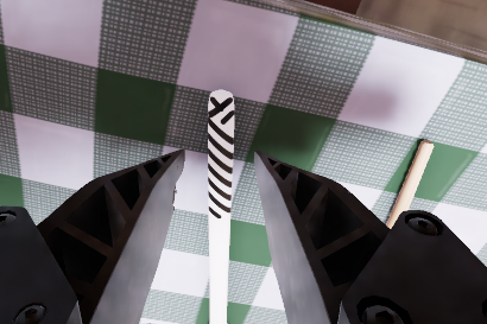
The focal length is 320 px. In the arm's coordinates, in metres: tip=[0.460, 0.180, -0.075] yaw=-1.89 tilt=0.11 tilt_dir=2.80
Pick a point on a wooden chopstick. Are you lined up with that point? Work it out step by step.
Wooden chopstick: at (404, 199)
Where the gripper would land: (220, 148)
Offset right in the picture ≈ 0.077 m
Offset up in the picture ≈ -0.024 m
Picture right, in the arm's axes = (cos(yaw), sin(yaw)) = (cos(-1.89), sin(-1.89)) = (-0.314, -0.949)
Picture up, in the arm's axes = (-sin(yaw), cos(yaw)) = (0.949, -0.314)
Move = offset right × picture right + offset up × picture up = 0.077 × (-0.314, -0.949) + (-0.024) × (0.949, -0.314) = (-0.047, -0.066) m
New position = tip + move = (0.460, 0.180) + (-0.047, -0.066) = (0.413, 0.114) m
Distance to move = √((-0.047)² + (-0.066)²) = 0.081 m
Lined up (within 0.02 m)? 0.081 ≥ 0.02, so no
